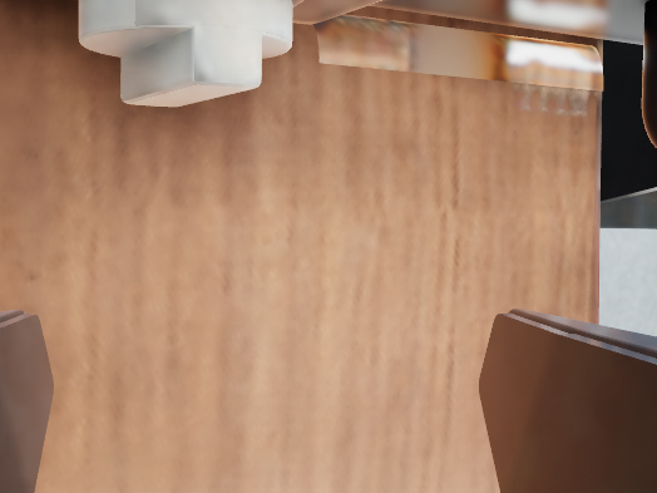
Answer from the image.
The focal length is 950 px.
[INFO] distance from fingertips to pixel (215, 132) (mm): 60
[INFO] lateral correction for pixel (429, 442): right
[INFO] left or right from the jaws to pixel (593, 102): right
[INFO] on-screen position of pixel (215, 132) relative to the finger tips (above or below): above
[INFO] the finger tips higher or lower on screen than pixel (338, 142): lower
